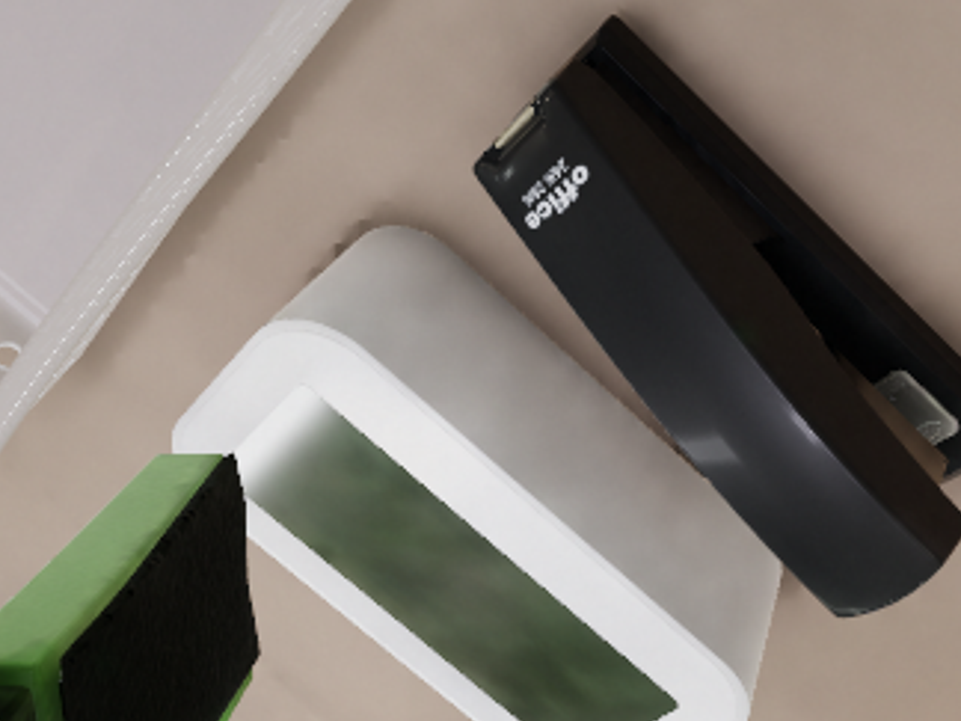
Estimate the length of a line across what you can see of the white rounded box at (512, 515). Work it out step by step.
True size: about 8.2 cm
Edges: (388, 652), (617, 400)
Size in the image = sqrt((617 - 388)^2 + (652 - 400)^2) = 341 px
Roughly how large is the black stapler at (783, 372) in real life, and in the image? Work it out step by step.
True size: about 11.2 cm
Edges: (520, 110), (956, 545)
Size in the image = sqrt((956 - 520)^2 + (545 - 110)^2) = 616 px
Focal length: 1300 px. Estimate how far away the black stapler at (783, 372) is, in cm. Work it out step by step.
Depth = focal length * true size / size in the image = 1300 * 11.2 / 616 = 23.6 cm
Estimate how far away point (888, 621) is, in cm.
32.3
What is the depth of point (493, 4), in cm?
26.0
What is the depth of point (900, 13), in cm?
23.5
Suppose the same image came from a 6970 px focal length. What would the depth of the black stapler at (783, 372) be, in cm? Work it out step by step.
Depth = focal length * true size / size in the image = 6970 * 11.2 / 616 = 126.7 cm
